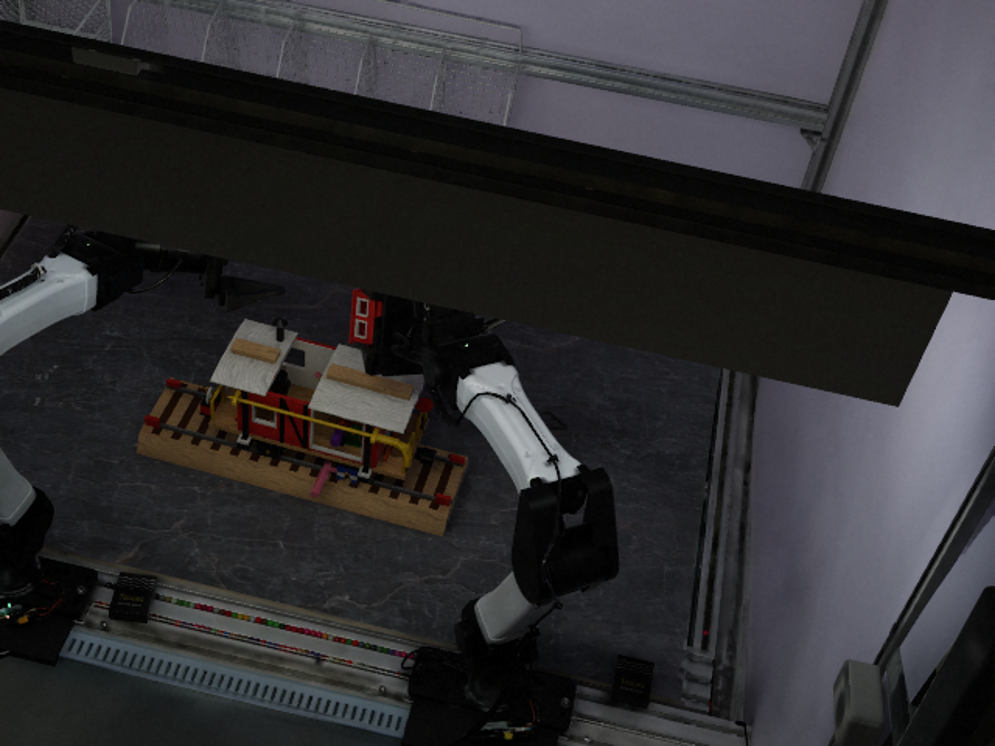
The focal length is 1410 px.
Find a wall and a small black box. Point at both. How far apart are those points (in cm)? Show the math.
Wall: at (300, 432), depth ≈ 181.7 cm
Small black box: at (128, 592), depth ≈ 173.9 cm
Offset across the image ≈ 28.1 cm
Depth offset = 181.7 − 173.9 = 7.8 cm
Straight-line distance = √(offset across the image² + depth offset²) = √(28.1² + 7.8²) = 29.2 cm
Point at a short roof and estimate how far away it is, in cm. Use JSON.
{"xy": [257, 348], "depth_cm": 181.0}
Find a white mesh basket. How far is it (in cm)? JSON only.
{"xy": [106, 39], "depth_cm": 204.5}
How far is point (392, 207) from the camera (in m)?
0.879
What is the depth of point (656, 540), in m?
1.915
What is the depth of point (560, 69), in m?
1.975
